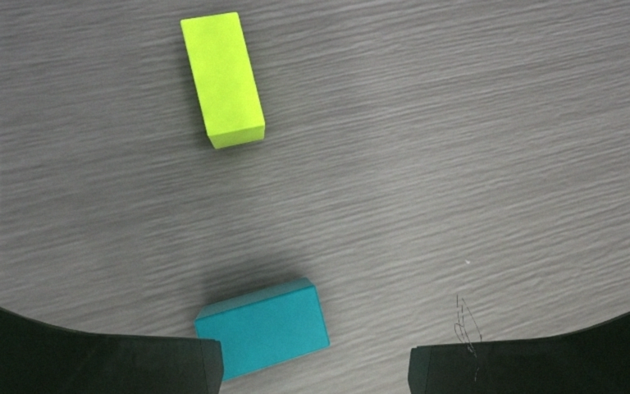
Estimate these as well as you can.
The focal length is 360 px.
Query: How far should the hand move laterally to line up with the lime green block @ (233, 120)? (Unit: cm) Reply in plain English.
Result: Probably 3.3 centimeters to the left.
Query: How much reach is still needed along the approach axis to get level with the lime green block @ (233, 120)? (Unit: cm) Reply in plain English.
Result: Still 7.0 centimeters.
Query: How far must the jaws travel forward to reach the level of the surface at (545, 314)? (Unit: cm) Reply in plain English.
Result: It's 8.2 centimeters.
